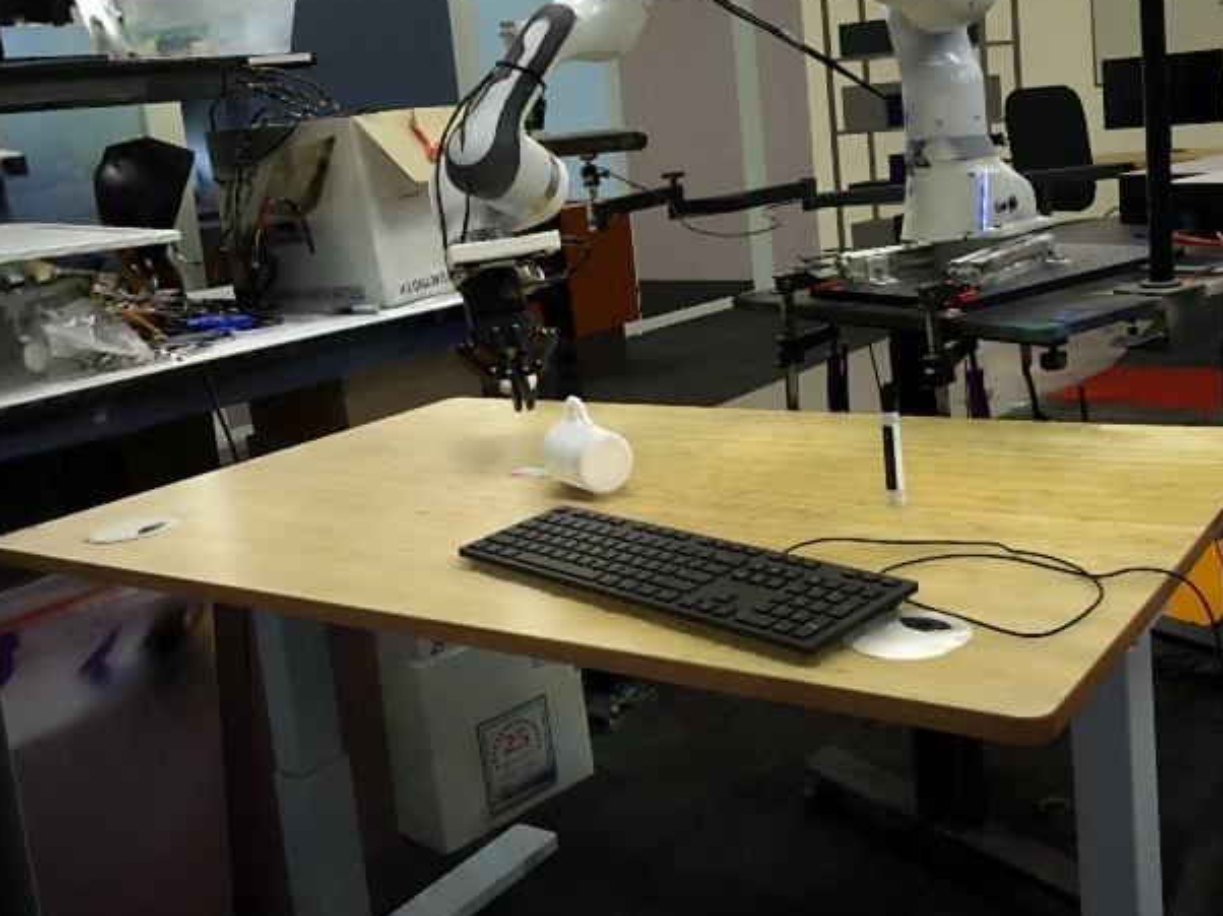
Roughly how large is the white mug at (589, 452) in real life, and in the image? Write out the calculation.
Real size ≈ 10.3 cm
Opposite edges: (550, 429), (628, 475)
Size in pixels = √((628 − 550)² + (475 − 429)²) = 91 px
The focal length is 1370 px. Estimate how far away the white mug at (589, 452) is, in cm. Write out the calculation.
Depth = focal length × real size / size in pixels = 1370 × 10.3 / 91 = 155.1 cm
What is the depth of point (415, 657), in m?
2.191
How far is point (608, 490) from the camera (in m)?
1.472
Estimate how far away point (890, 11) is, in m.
1.887
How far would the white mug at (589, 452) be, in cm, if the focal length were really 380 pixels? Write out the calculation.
Depth = focal length × real size / size in pixels = 380 × 10.3 / 91 = 43.0 cm
